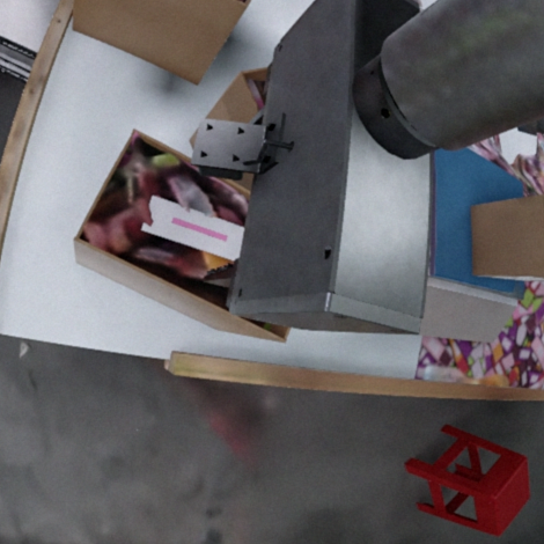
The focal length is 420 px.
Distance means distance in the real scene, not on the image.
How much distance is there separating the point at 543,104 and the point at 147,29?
0.480 m

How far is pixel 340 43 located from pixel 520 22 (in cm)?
8.9

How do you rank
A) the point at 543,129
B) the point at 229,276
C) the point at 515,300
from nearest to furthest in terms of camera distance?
the point at 229,276 → the point at 543,129 → the point at 515,300

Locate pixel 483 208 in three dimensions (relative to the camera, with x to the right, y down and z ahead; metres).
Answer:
(0.321, -0.098, 0.572)

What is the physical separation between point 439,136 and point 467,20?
40 millimetres

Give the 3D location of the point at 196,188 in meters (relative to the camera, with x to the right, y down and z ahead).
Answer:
(-0.062, -0.070, 0.337)

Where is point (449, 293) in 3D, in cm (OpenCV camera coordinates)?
(27.3, 2.8, 59.7)

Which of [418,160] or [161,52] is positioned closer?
[418,160]

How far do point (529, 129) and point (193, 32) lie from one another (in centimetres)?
36.9

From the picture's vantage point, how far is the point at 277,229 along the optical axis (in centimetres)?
17.1

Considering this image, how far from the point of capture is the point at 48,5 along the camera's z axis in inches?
26.48

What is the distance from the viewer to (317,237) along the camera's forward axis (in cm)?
14.0

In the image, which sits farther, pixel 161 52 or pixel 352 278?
pixel 161 52

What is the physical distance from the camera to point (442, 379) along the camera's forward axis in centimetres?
70.0

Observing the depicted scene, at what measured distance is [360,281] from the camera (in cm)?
13.2

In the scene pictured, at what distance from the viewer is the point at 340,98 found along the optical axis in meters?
0.145

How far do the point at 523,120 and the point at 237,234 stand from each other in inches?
10.46

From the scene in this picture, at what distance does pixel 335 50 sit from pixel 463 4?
0.245 ft

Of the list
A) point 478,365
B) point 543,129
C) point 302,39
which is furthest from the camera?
point 478,365

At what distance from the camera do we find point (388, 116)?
0.429ft

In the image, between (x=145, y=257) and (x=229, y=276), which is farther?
(x=145, y=257)

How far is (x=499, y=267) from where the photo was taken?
0.545 meters

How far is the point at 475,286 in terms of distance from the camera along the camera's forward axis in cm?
60.5
